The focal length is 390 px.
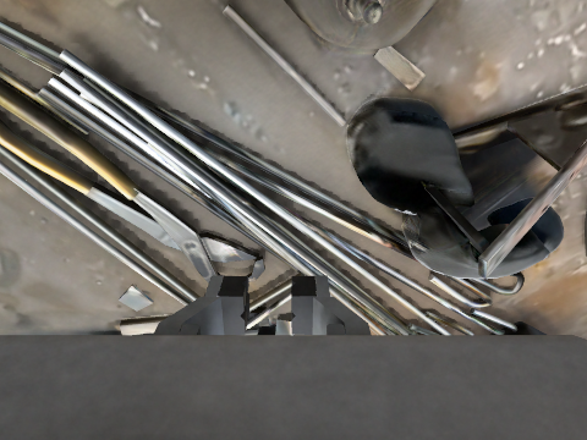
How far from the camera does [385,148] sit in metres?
0.262

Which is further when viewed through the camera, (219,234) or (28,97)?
(219,234)

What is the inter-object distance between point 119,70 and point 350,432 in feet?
0.756

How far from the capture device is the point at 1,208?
0.940 feet

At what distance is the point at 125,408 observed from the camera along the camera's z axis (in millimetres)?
88

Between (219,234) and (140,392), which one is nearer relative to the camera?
(140,392)

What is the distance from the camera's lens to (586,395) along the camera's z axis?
0.297 ft

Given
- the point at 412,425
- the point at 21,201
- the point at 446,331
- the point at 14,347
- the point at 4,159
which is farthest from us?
the point at 446,331

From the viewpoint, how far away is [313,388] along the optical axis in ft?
0.306

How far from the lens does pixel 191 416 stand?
86 mm

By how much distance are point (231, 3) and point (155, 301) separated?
260mm

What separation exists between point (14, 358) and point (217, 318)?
61mm

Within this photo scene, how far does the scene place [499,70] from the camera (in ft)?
0.802

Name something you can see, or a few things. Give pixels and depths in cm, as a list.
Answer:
- long thin metal rod [254,226]: 29.8 cm
- triangular metal bracket [581,110]: 24.9 cm
- yellow handled pliers [158,224]: 29.5 cm

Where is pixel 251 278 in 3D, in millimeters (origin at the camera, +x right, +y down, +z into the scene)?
(-36, 50, 334)

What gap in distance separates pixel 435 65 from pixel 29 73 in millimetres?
243

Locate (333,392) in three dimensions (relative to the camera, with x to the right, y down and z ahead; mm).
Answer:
(9, 41, 92)

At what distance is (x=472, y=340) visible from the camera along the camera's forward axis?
0.108 metres
